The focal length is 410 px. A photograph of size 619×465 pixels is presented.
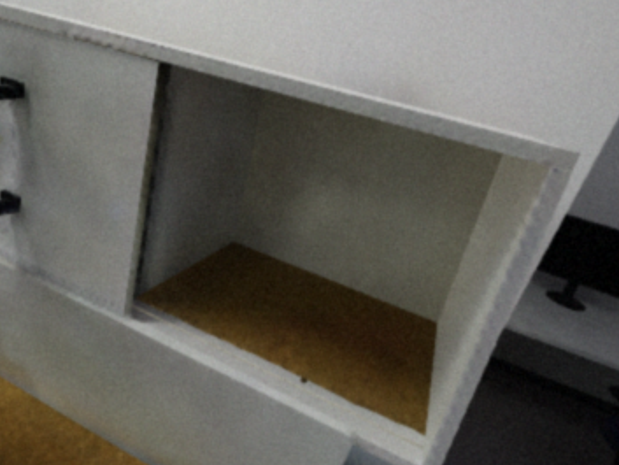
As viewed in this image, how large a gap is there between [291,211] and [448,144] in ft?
1.105

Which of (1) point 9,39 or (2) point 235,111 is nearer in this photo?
(1) point 9,39

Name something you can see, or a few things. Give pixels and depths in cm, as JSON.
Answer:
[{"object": "white cabinet sliding door", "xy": [92, 144], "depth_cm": 54.6}]

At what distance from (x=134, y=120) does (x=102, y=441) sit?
527 millimetres

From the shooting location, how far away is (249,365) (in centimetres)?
58.5

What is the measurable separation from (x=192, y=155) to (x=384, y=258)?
0.420 metres

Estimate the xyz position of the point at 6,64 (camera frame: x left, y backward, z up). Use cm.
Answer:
(43.3, -56.3, 24.2)

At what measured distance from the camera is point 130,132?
520mm

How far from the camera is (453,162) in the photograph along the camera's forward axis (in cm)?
73.2

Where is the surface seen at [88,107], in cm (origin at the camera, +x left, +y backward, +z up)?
(29.5, -53.3, 16.8)

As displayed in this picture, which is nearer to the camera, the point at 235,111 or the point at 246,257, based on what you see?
the point at 235,111

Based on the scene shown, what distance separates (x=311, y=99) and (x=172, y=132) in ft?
0.856

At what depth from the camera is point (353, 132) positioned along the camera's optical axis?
2.549 feet

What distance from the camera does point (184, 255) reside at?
754 millimetres

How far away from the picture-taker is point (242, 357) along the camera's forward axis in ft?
1.960

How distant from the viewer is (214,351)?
0.593 meters

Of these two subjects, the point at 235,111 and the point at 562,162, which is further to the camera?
the point at 235,111

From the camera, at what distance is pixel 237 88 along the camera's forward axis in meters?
0.715
